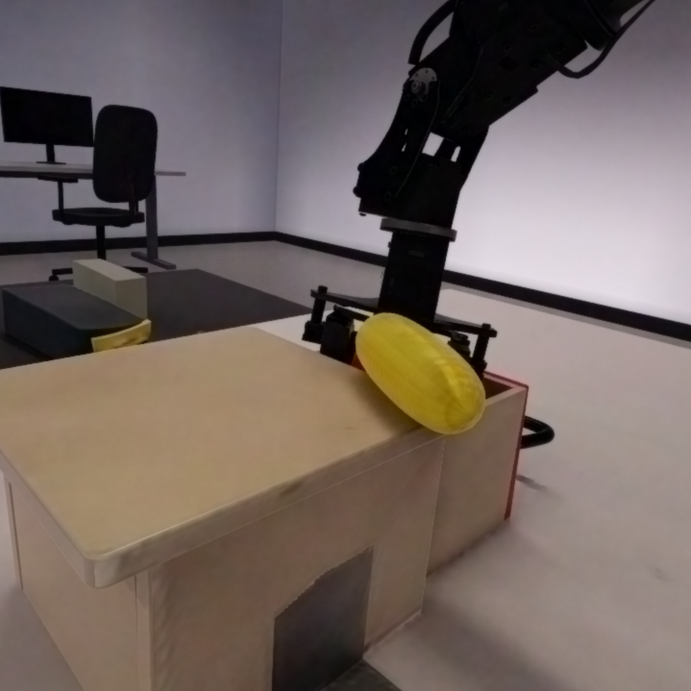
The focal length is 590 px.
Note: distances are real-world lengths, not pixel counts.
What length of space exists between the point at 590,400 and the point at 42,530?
480mm

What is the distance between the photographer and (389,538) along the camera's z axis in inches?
9.53

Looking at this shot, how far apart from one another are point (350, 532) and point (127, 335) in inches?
23.07

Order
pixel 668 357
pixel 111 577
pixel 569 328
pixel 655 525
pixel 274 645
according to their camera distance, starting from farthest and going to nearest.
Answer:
pixel 569 328
pixel 668 357
pixel 655 525
pixel 274 645
pixel 111 577

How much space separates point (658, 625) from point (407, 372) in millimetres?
189

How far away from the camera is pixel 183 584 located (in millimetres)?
169

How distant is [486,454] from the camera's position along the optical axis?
314 mm

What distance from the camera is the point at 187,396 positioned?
0.243 m

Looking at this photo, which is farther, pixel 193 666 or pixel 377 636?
pixel 377 636

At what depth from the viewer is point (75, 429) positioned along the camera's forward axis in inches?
8.22

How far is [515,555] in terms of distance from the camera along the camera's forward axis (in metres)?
0.328

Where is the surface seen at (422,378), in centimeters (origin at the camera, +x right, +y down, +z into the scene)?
(2.8, 1.2, 21.3)

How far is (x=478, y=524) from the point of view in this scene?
32.9 cm

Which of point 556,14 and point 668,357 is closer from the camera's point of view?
point 556,14

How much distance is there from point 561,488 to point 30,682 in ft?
1.051

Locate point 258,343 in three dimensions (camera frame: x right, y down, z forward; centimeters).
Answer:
(-4.7, -0.1, 31.6)

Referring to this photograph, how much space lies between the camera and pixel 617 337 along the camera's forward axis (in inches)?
30.70
